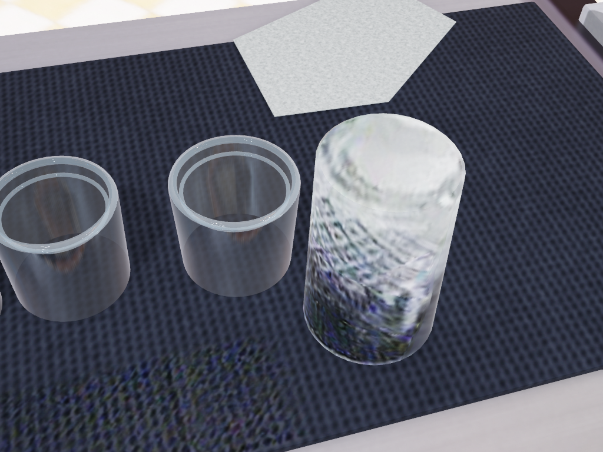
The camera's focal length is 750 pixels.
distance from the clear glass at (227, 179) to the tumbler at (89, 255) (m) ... 0.100
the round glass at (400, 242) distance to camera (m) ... 0.404
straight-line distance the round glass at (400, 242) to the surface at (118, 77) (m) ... 0.386
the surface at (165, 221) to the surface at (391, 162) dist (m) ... 0.221
